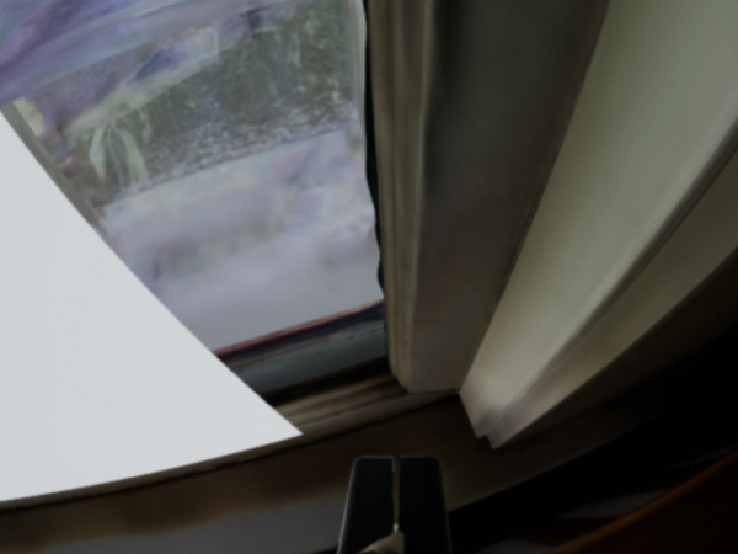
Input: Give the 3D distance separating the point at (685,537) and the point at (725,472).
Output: About 2.9 cm.
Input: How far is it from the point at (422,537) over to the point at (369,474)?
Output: About 1.7 cm.
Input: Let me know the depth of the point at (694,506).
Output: About 12.2 cm.
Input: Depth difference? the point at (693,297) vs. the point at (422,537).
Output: About 4.5 cm.
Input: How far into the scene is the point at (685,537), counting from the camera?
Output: About 11.8 cm.
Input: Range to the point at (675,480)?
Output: About 27.3 cm.
